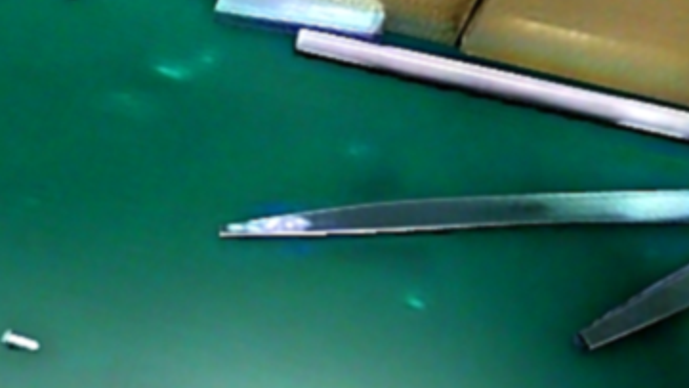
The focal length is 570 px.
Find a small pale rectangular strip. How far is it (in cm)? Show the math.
Pixel: (258, 6)
Edges: (217, 0), (383, 28)
Size in the image = √((383 − 217)² + (28 − 0)²) = 168 px
Real size ≈ 5.2 cm
Distance from the camera = focal length × real size / size in the image = 570 × 5.2 / 168 = 17.6 cm
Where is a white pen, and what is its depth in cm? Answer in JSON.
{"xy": [386, 60], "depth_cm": 16.6}
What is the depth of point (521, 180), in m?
0.15
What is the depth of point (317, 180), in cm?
14.7
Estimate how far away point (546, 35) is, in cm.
16.9
